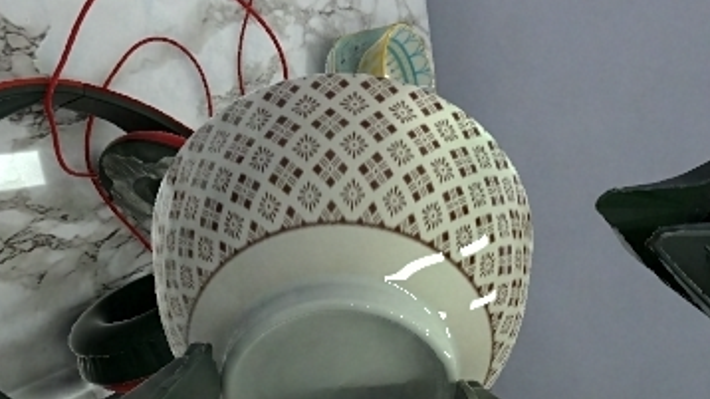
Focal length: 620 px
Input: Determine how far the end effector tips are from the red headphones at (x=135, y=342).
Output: Estimated at 19.3 cm.
